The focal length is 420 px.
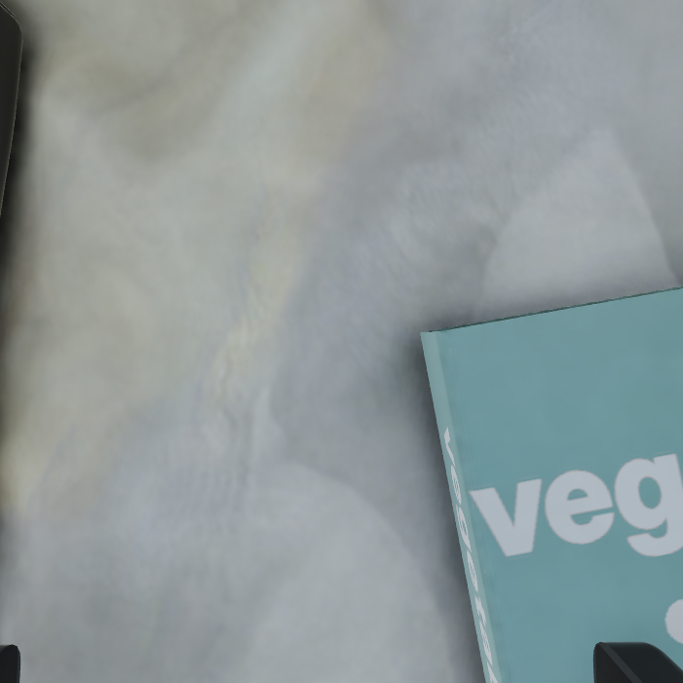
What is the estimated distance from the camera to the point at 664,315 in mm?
106

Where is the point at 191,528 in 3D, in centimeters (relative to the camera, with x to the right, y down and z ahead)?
(-4.3, 5.2, 12.3)

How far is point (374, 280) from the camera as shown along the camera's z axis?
119 millimetres

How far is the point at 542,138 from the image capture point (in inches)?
5.21

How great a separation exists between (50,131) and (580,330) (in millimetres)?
159

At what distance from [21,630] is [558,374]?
15.8 cm

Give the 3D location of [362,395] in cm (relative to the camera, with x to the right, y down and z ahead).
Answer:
(0.6, 1.5, 12.9)

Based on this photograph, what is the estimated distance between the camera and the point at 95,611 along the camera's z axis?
12.2 cm

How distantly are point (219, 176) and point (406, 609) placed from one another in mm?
142

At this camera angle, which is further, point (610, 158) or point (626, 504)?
point (610, 158)

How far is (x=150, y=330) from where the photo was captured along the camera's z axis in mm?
127

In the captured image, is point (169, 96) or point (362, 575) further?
point (362, 575)

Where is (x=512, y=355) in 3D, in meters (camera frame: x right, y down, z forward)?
(0.042, 0.003, 0.104)

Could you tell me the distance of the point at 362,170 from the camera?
0.111 metres

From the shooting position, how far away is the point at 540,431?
0.105 metres

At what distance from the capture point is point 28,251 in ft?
0.417

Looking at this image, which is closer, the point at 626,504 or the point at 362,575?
the point at 626,504

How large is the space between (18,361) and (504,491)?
0.479ft

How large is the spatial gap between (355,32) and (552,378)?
0.106 m

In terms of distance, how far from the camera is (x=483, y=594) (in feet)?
0.356

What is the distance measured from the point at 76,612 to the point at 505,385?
132 mm
